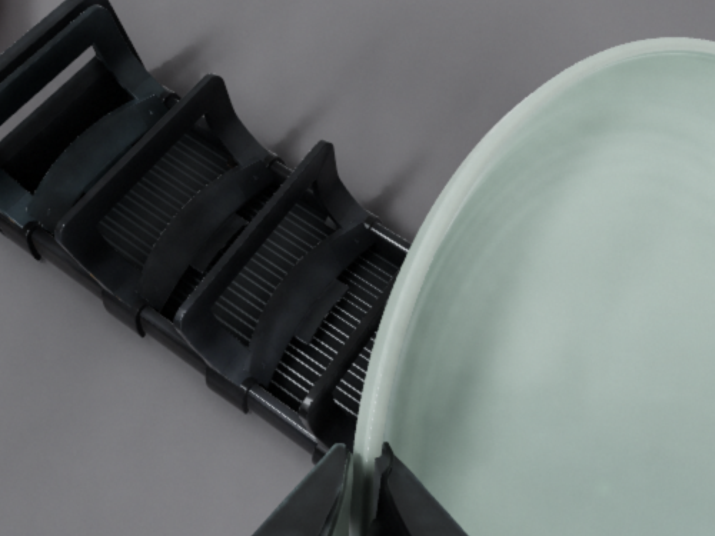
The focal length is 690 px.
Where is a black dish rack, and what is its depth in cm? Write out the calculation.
Pixel: (226, 223)
Edges: (114, 317), (251, 134)
Apparent size = √((251 - 114)² + (317 - 134)²) = 229 px
Physical size ≈ 11.4 cm
Depth = focal length × physical size / apparent size = 690 × 11.4 / 229 = 34.3 cm
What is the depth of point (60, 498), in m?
0.317
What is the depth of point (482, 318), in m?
0.156
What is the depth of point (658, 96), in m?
0.172
